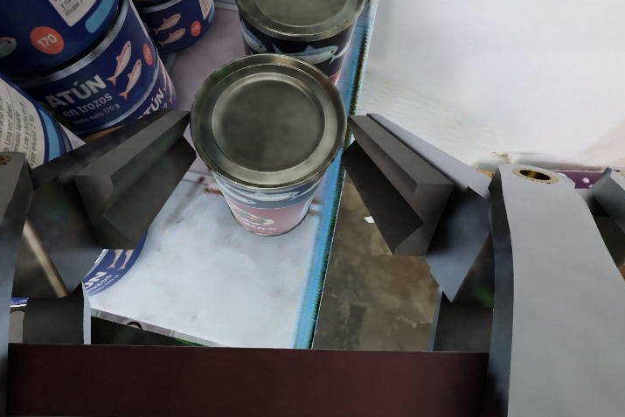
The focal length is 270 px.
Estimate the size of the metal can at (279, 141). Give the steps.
Physical span ≈ 6.4 cm
Edge pixels: (233, 59), (312, 201)
Span in pixels = √((312 - 233)² + (201 - 59)²) = 162 px
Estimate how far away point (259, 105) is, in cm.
9.9
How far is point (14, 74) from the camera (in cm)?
11.0
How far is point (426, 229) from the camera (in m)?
0.061
